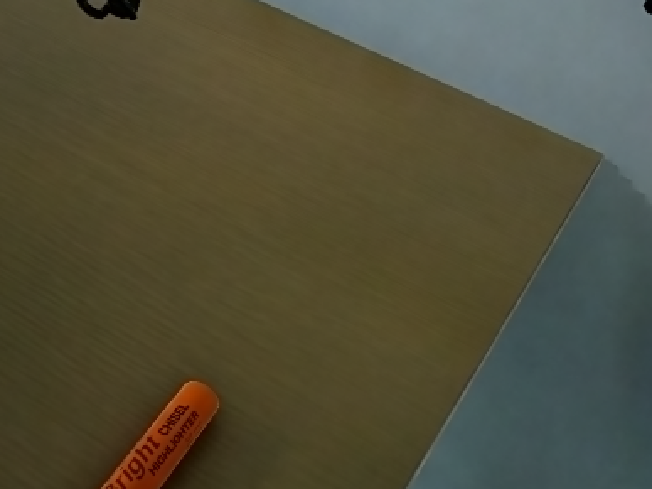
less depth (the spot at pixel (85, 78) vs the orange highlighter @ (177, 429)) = orange highlighter @ (177, 429)
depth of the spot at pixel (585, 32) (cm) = 60.7
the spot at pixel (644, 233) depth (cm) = 65.6
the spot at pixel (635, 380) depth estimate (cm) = 71.9
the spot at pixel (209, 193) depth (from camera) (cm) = 50.7
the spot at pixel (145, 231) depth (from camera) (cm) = 46.9
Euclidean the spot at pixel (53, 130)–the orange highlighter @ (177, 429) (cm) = 24.0
